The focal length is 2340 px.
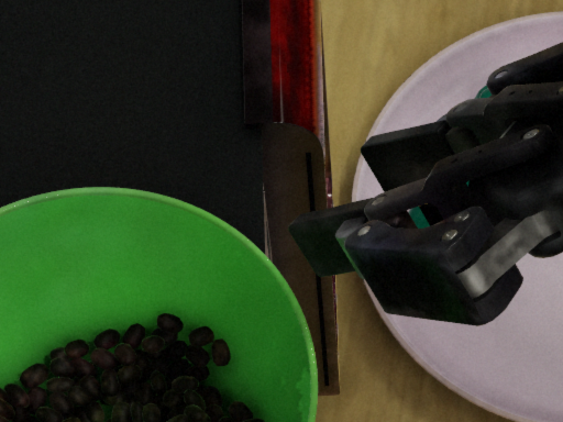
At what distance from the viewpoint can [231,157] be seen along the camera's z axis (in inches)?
36.06

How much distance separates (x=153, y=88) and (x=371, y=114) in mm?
340

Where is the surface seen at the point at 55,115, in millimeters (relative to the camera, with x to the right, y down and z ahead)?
(-90, -38, 929)

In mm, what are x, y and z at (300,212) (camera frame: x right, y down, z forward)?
(8, 1, 984)

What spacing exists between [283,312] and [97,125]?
149 millimetres

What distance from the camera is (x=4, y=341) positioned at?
2.821 feet

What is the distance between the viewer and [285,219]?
98.9 centimetres

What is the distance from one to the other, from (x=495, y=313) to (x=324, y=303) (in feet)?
1.27

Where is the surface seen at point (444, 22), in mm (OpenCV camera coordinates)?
(90, -104, 1284)

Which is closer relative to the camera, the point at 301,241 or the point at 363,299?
the point at 301,241

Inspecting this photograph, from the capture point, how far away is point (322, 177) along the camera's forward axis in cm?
95.8

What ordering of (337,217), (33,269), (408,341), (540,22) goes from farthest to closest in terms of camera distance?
(540,22)
(408,341)
(33,269)
(337,217)

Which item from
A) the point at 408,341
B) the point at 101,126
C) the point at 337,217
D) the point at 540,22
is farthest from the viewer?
the point at 540,22

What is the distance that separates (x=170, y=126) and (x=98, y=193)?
9.8 centimetres

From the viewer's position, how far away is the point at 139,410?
0.85 m

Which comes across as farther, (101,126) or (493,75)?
(101,126)

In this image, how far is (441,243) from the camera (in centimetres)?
67.3

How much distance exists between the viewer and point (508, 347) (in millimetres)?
1188

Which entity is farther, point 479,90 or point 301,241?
point 479,90

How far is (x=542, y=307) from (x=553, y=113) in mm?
488

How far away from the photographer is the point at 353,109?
49.60 inches

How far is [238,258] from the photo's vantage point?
2.715ft

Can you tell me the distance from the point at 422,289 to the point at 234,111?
0.25 m
